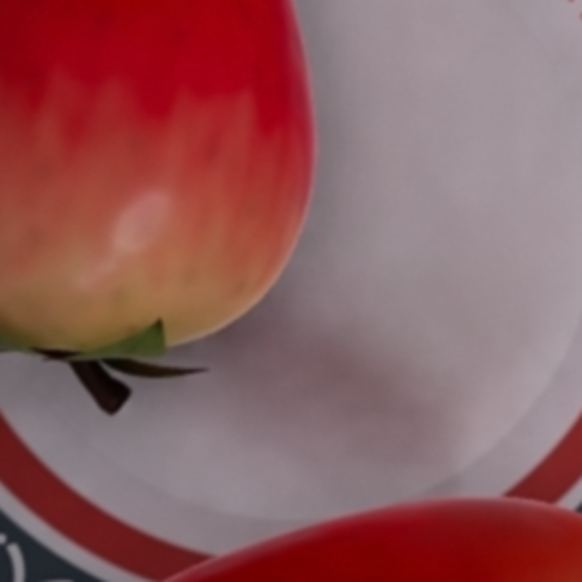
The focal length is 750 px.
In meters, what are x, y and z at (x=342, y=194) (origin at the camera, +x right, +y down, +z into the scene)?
(0.009, -0.017, 0.132)

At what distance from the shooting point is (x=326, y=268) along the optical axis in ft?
0.437

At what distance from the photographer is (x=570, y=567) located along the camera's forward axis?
6.9 cm

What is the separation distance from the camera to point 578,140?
0.128 meters

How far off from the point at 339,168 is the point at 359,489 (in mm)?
58

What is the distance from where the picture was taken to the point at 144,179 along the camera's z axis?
3.31 inches

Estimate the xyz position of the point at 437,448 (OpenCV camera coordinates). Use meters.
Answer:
(0.027, 0.029, 0.136)

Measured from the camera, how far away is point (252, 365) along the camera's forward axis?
0.136 meters

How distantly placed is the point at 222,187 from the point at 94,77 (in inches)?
0.71

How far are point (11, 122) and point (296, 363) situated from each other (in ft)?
0.225

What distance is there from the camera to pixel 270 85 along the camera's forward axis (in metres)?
0.092

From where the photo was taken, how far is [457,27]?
0.127 meters

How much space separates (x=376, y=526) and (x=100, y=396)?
0.047 metres

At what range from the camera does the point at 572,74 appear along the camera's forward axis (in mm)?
127
